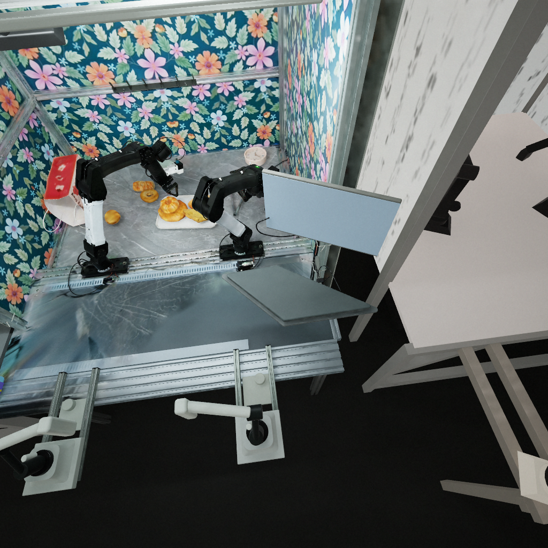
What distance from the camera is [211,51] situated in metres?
1.373

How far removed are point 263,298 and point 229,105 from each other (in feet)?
4.067

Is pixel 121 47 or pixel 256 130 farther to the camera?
pixel 256 130

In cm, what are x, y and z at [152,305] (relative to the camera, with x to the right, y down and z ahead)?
(-50.4, 12.9, 124.4)

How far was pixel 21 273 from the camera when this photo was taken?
1277 mm

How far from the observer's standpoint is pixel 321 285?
2.814 feet

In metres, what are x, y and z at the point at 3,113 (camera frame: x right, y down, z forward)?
(-1.154, -0.684, 1.283)

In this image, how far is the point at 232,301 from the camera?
1.240m

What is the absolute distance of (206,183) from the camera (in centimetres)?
101.7

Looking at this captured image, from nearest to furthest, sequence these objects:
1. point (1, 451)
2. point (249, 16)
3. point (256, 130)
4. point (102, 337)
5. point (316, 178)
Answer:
point (1, 451) → point (316, 178) → point (102, 337) → point (249, 16) → point (256, 130)

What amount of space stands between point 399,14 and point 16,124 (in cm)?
155.9

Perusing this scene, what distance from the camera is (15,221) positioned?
4.214 feet

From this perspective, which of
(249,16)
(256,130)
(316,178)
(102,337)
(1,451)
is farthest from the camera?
(256,130)

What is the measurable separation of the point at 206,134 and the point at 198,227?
62.7 cm

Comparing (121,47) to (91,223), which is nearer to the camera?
(91,223)

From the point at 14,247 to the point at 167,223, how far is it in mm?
619

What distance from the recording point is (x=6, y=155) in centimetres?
122.1

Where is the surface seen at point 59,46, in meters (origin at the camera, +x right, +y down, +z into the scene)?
(-0.918, -0.973, 1.289)

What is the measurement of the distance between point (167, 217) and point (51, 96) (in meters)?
0.782

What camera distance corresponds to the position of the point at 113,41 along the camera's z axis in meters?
1.296

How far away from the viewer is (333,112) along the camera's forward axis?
77.1cm

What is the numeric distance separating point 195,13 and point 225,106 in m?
1.305
